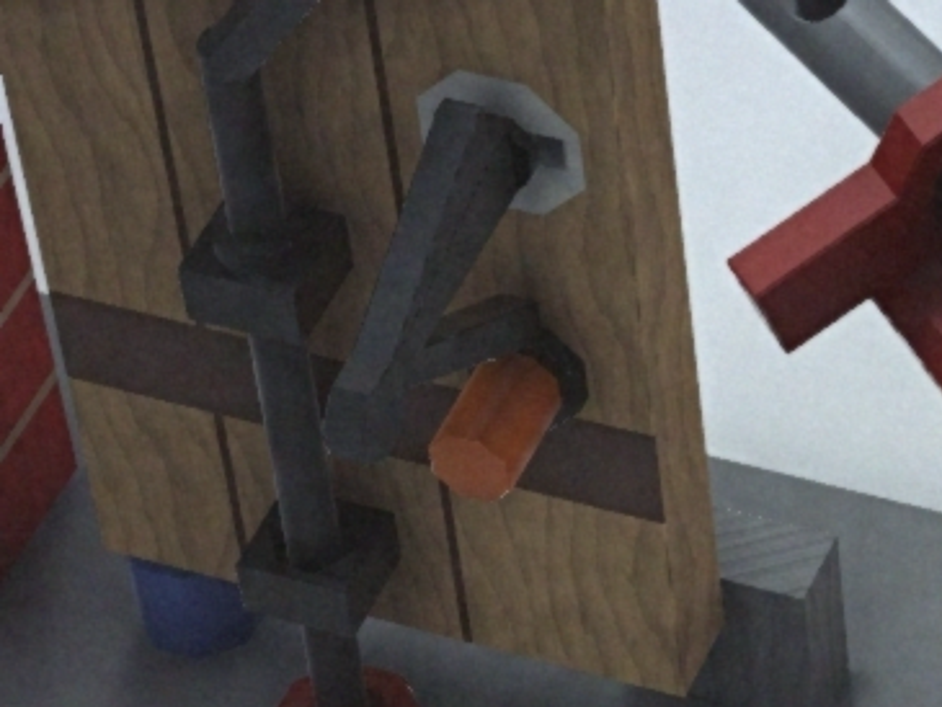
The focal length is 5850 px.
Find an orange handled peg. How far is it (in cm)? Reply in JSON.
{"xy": [491, 455], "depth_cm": 80.3}
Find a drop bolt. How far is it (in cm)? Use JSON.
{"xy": [261, 238], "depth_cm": 80.5}
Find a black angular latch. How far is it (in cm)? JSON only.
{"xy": [440, 220], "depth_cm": 76.9}
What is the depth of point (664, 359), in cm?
81.9
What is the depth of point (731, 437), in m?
0.939
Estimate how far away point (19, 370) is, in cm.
90.1
